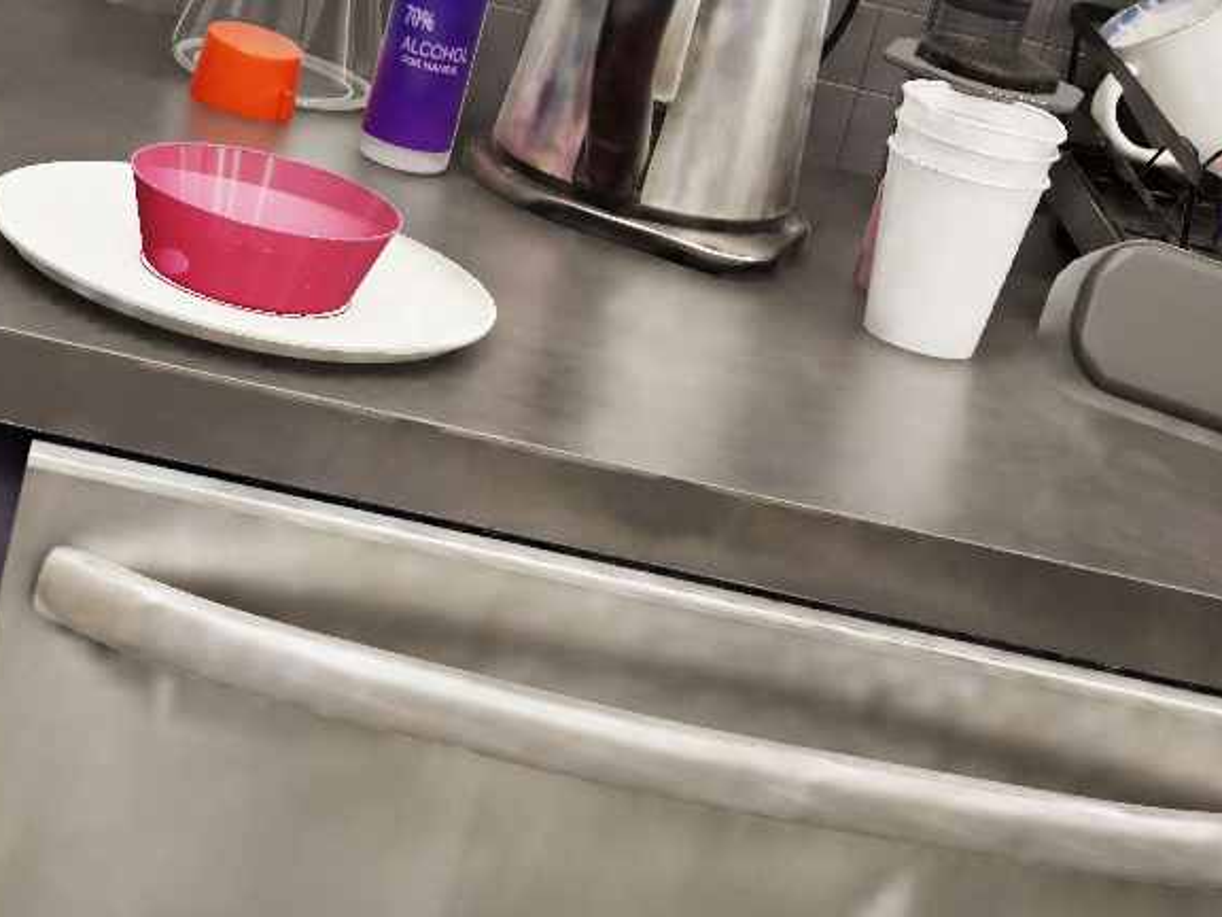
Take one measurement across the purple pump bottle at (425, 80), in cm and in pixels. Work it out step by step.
Real size ≈ 4.6 cm
Opposite edges: (375, 68), (466, 90)
Size in the image = √((466 − 375)² + (90 − 68)²) = 94 px
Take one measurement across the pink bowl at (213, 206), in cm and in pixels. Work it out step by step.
Real size ≈ 10.5 cm
Opposite edges: (135, 202), (375, 262)
Size in the image = √((375 − 135)² + (262 − 202)²) = 247 px
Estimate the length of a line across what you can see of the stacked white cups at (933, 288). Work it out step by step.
Real size ≈ 9.1 cm
Opposite edges: (916, 351), (965, 174)
Size in the image = √((965 − 916)² + (351 − 174)²) = 184 px
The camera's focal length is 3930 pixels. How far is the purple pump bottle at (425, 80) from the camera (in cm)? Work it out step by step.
Depth = focal length × real size ÷ size in the image = 3930 × 4.6 ÷ 94 = 192.3 cm
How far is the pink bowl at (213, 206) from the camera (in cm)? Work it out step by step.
Depth = focal length × real size ÷ size in the image = 3930 × 10.5 ÷ 247 = 167.1 cm
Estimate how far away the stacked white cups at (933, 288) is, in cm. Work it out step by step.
Depth = focal length × real size ÷ size in the image = 3930 × 9.1 ÷ 184 = 194.4 cm
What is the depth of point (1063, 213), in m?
2.099
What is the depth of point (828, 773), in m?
1.579
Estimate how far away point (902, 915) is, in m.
1.668
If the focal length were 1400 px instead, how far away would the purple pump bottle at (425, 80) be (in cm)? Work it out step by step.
Depth = focal length × real size ÷ size in the image = 1400 × 4.6 ÷ 94 = 68.5 cm
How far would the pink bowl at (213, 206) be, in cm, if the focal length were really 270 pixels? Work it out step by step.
Depth = focal length × real size ÷ size in the image = 270 × 10.5 ÷ 247 = 11.5 cm
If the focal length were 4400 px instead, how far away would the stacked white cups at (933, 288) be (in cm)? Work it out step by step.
Depth = focal length × real size ÷ size in the image = 4400 × 9.1 ÷ 184 = 217.6 cm
